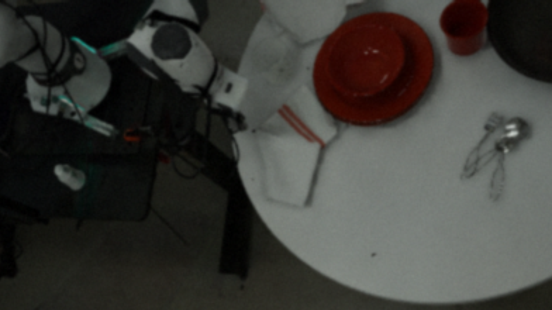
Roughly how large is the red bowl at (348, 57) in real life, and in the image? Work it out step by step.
Physical size ≈ 16.3 cm
Edges: (326, 59), (404, 59)
Size in the image = 404 - 326 = 78 px
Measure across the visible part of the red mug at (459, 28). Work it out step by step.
Physical size ≈ 8.5 cm
Edges: (441, 28), (485, 28)
Size in the image = 485 - 441 = 44 px
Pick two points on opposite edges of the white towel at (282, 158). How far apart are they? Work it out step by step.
Physical size ≈ 23.9 cm
Edges: (265, 192), (316, 96)
Size in the image = √((316 - 265)² + (192 - 96)²) = 109 px
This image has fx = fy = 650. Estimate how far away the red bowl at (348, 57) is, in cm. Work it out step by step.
Depth = focal length × physical size / size in the image = 650 × 16.3 / 78 = 135.8 cm
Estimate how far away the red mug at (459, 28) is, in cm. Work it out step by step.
Depth = focal length × physical size / size in the image = 650 × 8.5 / 44 = 125.6 cm
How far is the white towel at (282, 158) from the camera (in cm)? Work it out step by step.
Depth = focal length × physical size / size in the image = 650 × 23.9 / 109 = 142.5 cm
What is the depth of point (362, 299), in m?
2.039
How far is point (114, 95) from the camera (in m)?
1.578
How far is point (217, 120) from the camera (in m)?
2.397
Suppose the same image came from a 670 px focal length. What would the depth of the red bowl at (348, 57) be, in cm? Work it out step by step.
Depth = focal length × physical size / size in the image = 670 × 16.3 / 78 = 140.0 cm
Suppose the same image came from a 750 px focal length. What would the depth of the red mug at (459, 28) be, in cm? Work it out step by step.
Depth = focal length × physical size / size in the image = 750 × 8.5 / 44 = 144.9 cm
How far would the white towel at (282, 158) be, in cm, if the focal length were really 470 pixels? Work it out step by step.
Depth = focal length × physical size / size in the image = 470 × 23.9 / 109 = 103.1 cm
